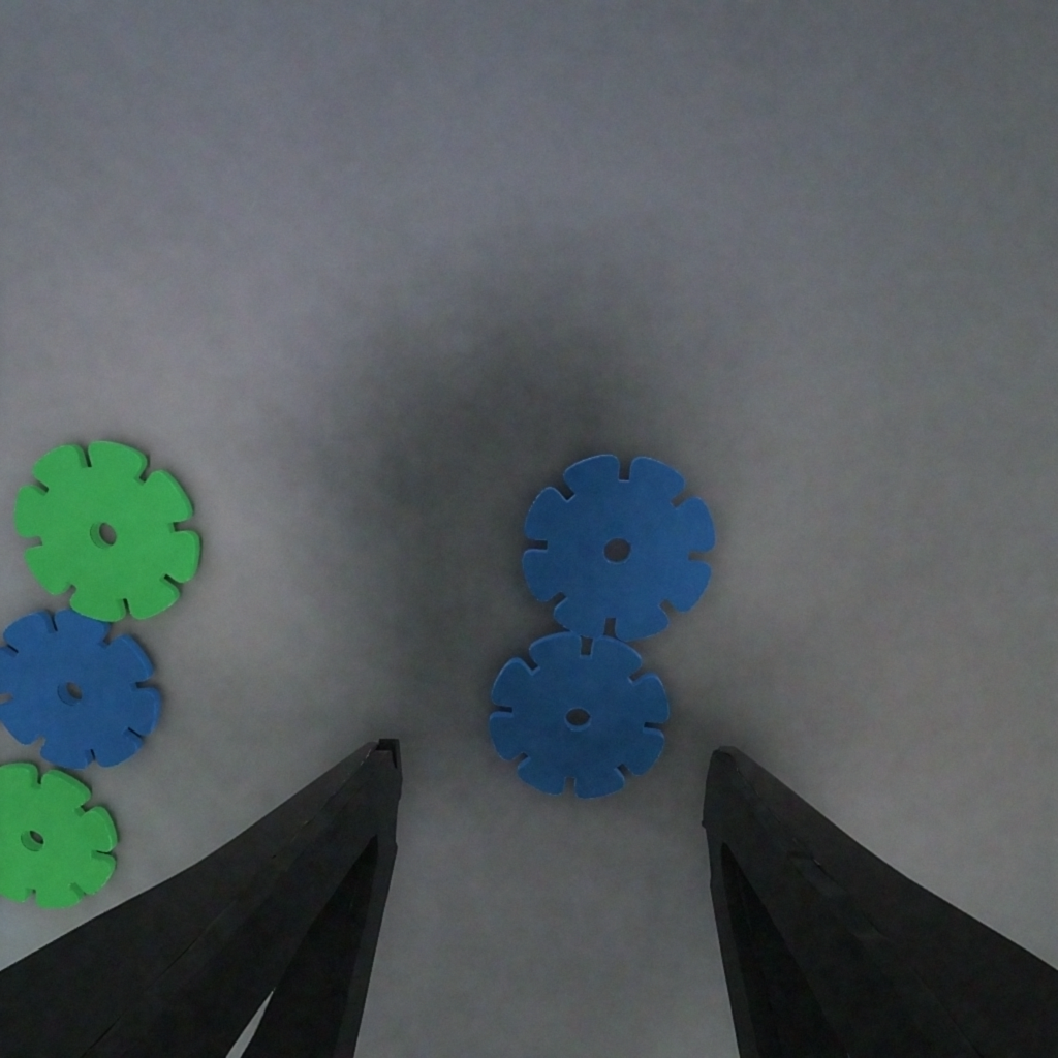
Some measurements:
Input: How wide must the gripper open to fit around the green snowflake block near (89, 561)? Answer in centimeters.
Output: 2.7
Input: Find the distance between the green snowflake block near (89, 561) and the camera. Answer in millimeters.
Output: 105
